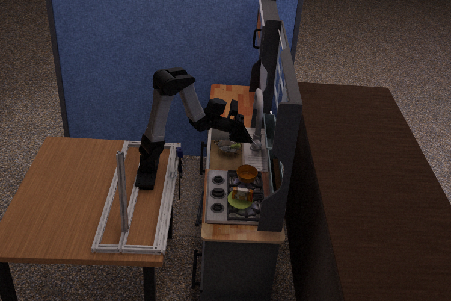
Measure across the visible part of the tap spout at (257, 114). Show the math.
Actual size ≈ 20.0 cm
Opposite edges: (257, 88), (257, 135)
Size in pixels = 135 − 88 = 47 px
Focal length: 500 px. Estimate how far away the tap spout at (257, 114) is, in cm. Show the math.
Depth = focal length × actual size ÷ size in pixels = 500 × 20.0 ÷ 47 = 212.8 cm
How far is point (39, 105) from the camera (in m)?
3.257
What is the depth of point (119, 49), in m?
2.529
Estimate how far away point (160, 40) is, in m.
2.514
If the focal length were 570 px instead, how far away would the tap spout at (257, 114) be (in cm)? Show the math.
Depth = focal length × actual size ÷ size in pixels = 570 × 20.0 ÷ 47 = 242.6 cm
